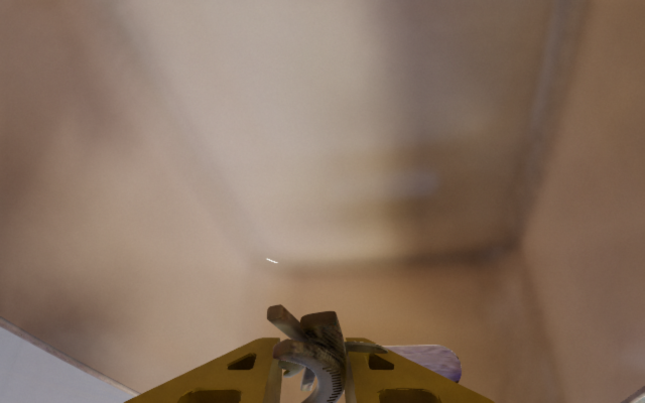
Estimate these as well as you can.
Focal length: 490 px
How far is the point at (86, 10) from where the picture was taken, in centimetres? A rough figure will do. 17 cm.
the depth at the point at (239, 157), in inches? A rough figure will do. It's 10 in away.
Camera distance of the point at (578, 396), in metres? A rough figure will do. Roughly 0.23 m from the viewpoint.
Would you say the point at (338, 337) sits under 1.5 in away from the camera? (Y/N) N.
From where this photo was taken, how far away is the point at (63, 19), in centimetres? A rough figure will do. The camera is 16 cm from the point at (63, 19).
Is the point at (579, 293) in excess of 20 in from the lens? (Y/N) N.
